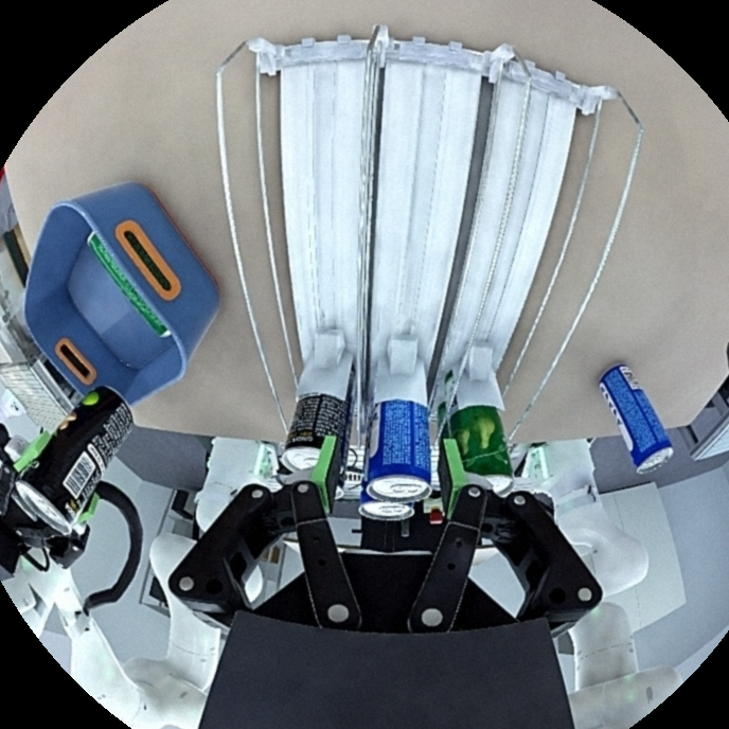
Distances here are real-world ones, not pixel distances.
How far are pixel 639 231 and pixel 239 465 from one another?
0.792m

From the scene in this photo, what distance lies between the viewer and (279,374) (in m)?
0.350

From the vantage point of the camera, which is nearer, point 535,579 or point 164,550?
point 535,579

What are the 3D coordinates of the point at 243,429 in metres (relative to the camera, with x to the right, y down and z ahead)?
(-0.197, 0.103, 0.446)

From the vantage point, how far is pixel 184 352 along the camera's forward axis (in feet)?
0.695

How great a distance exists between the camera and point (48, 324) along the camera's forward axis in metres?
0.244

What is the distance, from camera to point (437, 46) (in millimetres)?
109

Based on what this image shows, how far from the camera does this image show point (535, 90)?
4.70 inches

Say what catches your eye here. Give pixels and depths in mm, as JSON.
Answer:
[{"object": "black can", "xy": [102, 433], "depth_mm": 157}, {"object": "blue plastic bin", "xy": [96, 335], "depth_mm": 322}, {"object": "blue can", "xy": [387, 467], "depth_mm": 208}]

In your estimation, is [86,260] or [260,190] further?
[86,260]

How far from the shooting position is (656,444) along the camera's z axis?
0.629 feet

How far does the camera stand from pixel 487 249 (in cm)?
21.4

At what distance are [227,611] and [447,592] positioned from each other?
67mm

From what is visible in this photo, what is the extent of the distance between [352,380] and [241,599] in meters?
0.231

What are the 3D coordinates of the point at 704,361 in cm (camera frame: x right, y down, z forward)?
(54.0, -1.3, 24.7)

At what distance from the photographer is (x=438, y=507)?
79.9 cm

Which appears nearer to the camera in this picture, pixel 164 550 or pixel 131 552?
pixel 131 552

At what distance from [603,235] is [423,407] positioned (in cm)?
23.6
